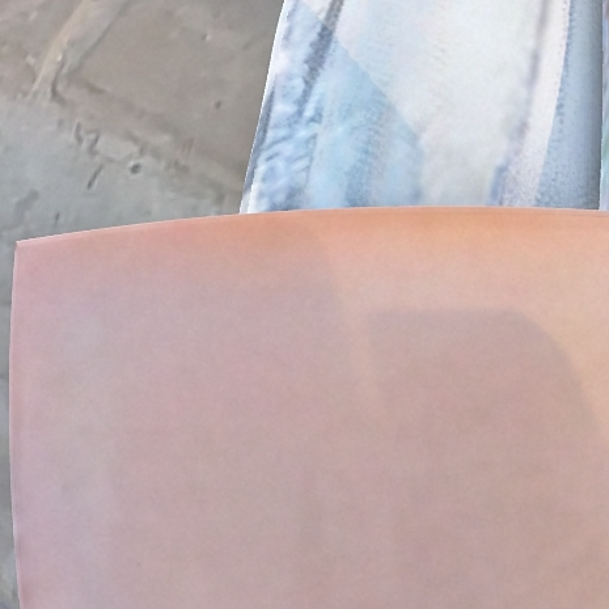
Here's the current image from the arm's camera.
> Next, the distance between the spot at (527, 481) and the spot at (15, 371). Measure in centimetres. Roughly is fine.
6 centimetres
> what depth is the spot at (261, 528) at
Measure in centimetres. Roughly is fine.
7 centimetres
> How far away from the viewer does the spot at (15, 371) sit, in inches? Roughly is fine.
3 inches
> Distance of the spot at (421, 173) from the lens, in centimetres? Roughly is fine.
15 centimetres
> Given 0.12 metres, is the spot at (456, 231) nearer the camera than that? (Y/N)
Y
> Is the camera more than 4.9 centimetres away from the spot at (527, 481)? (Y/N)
Y
